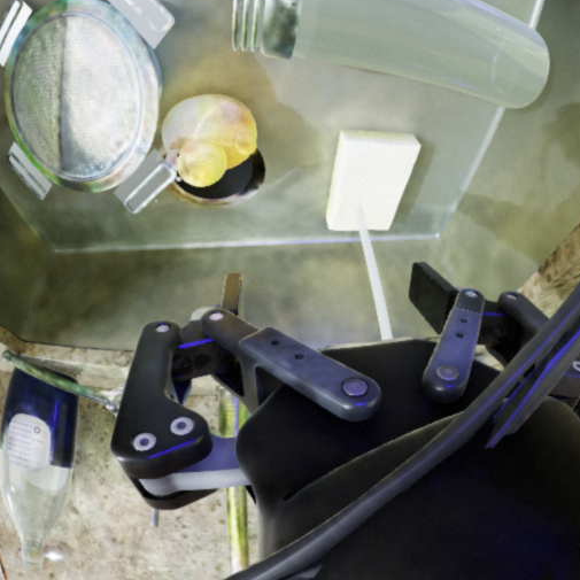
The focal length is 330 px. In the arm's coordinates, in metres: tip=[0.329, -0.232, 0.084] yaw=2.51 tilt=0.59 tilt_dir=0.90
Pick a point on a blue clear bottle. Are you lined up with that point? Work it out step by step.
Blue clear bottle: pixel (46, 426)
Going straight down, the gripper lands at: (301, 123)
Error right in the image ≈ -0.303 m
Error up in the image ≈ -0.204 m
Image right, in the arm's axes = (cos(yaw), sin(yaw)) = (cos(2.51), sin(2.51)) = (-0.807, 0.590)
Image up, in the arm's axes = (-sin(yaw), cos(yaw)) = (-0.590, -0.807)
Move = error right × image right + error up × image up = -0.303 × (-0.807, 0.590) + (-0.204) × (-0.590, -0.807) = (0.365, -0.014) m
Goal = tip + move = (0.329, -0.232) + (0.365, -0.014) = (0.694, -0.246) m
Length of the move = √(0.365² + (-0.014)²) = 0.365 m
Lined up (within 0.02 m)? 0.365 ≥ 0.02, so no
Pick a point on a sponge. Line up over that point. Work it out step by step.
Sponge: pixel (379, 157)
Going straight down, the gripper lands at: (301, 123)
Error right in the image ≈ 0.067 m
Error up in the image ≈ -0.019 m
Image right, in the arm's axes = (cos(yaw), sin(yaw)) = (cos(2.51), sin(2.51)) = (-0.807, 0.590)
Image up, in the arm's axes = (-sin(yaw), cos(yaw)) = (-0.590, -0.807)
Move = error right × image right + error up × image up = 0.067 × (-0.807, 0.590) + (-0.019) × (-0.590, -0.807) = (-0.043, 0.055) m
Goal = tip + move = (0.329, -0.232) + (-0.043, 0.055) = (0.286, -0.177) m
Length of the move = √((-0.043)² + 0.055²) = 0.070 m
Lined up already (within 0.02 m)? 0.070 ≥ 0.02, so no
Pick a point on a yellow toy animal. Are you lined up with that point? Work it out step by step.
Yellow toy animal: pixel (192, 136)
Going straight down, the gripper lands at: (301, 123)
Error right in the image ≈ -0.081 m
Error up in the image ≈ 0.020 m (measured in the arm's xy plane; from this camera angle, the point appears below the landing spot)
Image right, in the arm's axes = (cos(yaw), sin(yaw)) = (cos(2.51), sin(2.51)) = (-0.807, 0.590)
Image up, in the arm's axes = (-sin(yaw), cos(yaw)) = (-0.590, -0.807)
Move = error right × image right + error up × image up = -0.081 × (-0.807, 0.590) + 0.020 × (-0.590, -0.807) = (0.054, -0.064) m
Goal = tip + move = (0.329, -0.232) + (0.054, -0.064) = (0.383, -0.296) m
Length of the move = √(0.054² + (-0.064)²) = 0.084 m
Lined up (within 0.02 m)? 0.084 ≥ 0.02, so no
